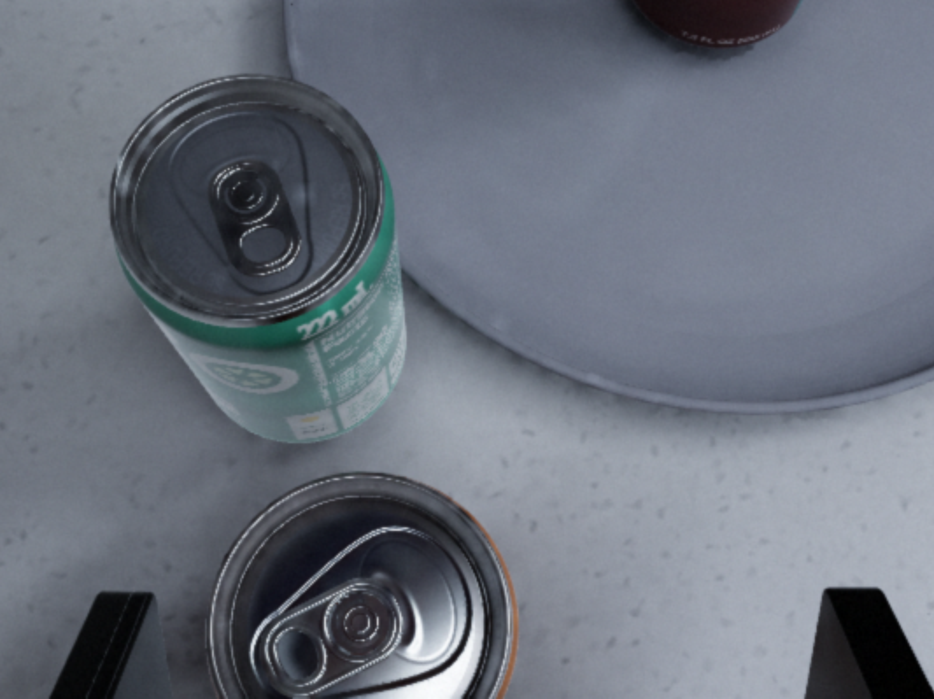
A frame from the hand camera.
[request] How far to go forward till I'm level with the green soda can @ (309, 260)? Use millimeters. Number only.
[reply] 77
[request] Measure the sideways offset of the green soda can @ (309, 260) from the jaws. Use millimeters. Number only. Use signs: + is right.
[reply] -34
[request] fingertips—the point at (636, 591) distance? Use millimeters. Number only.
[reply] 154
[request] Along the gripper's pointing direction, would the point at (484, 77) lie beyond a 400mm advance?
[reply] No.
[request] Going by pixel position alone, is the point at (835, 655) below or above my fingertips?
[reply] Below.
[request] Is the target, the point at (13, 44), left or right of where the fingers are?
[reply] left
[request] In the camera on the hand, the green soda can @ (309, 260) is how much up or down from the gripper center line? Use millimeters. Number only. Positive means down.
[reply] -18
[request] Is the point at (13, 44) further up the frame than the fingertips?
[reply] Yes.
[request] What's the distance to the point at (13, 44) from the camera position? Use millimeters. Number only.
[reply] 349
